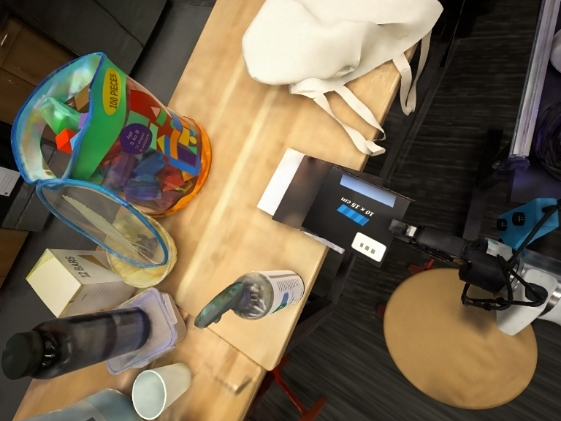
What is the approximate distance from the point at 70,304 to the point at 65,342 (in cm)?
17.0

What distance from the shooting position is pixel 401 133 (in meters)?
1.20

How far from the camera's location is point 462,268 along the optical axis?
16.98 inches

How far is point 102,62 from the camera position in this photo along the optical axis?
49.9 cm

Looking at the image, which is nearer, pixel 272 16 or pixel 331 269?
pixel 272 16

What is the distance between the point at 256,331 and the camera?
0.57m

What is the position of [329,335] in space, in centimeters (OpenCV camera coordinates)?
(26.3, 66.5, 145.3)

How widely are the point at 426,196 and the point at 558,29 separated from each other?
0.94 meters

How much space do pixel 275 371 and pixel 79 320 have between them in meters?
1.06

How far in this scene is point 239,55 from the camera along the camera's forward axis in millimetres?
738

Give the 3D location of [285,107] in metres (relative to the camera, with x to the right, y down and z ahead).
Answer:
(0.013, -0.249, 0.655)

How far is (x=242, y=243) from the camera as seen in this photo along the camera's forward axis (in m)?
0.62

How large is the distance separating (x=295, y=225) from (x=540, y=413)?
1412 millimetres

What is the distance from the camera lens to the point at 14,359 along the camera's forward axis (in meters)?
0.41

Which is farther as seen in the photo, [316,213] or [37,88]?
[37,88]

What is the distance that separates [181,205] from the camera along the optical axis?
0.69 meters

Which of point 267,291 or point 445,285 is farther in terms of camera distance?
point 445,285
